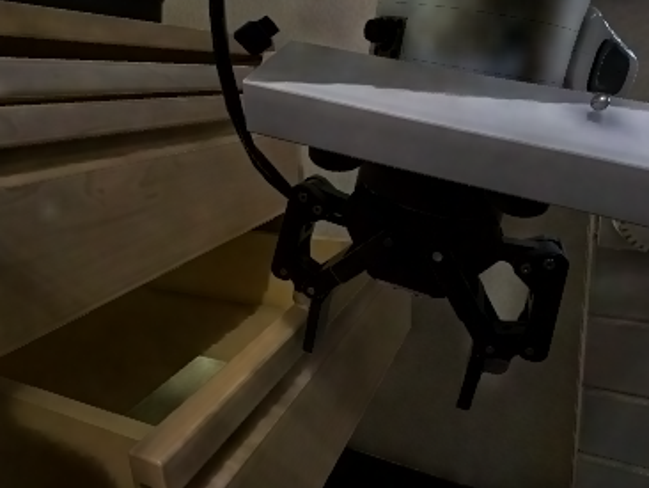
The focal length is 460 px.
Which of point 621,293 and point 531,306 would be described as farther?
point 621,293

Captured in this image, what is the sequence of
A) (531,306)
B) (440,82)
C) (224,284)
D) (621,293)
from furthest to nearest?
(224,284), (621,293), (531,306), (440,82)

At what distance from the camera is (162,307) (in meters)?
0.619

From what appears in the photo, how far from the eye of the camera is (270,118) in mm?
144

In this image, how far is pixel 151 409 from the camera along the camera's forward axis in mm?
389

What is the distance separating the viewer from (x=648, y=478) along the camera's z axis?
1.461 feet

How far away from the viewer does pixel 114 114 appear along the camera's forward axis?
0.318m

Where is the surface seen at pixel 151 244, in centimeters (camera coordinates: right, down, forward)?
(-13.4, -0.2, 36.2)

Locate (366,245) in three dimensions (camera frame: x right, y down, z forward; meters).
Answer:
(0.022, 0.000, 0.239)

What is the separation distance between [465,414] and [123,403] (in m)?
0.454

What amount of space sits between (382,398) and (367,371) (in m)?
0.324

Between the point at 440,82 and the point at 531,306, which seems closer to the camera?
the point at 440,82

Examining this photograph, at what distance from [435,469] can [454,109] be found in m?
0.709

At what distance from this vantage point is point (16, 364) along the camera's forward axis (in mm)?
508

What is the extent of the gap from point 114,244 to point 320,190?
17.0cm

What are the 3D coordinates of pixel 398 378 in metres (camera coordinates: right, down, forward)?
(0.109, 0.195, 0.701)

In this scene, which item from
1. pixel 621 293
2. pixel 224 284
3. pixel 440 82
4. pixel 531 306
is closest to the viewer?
pixel 440 82

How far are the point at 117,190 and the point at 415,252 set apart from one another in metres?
0.217

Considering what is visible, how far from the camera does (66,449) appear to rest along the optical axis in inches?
10.94

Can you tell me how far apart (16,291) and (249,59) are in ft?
1.201

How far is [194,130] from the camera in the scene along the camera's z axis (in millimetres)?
412

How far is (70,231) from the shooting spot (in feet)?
0.980
